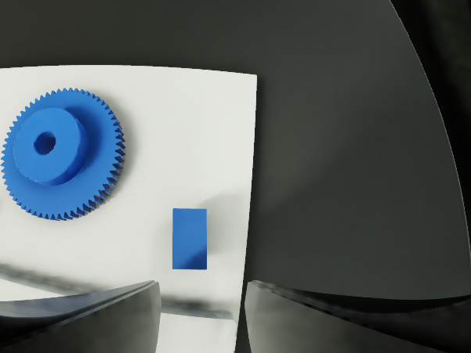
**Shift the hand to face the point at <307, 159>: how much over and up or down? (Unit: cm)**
right 5.1 cm and up 1.5 cm

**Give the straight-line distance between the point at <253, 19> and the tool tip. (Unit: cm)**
14.8 cm

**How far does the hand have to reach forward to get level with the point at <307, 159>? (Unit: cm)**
6.7 cm

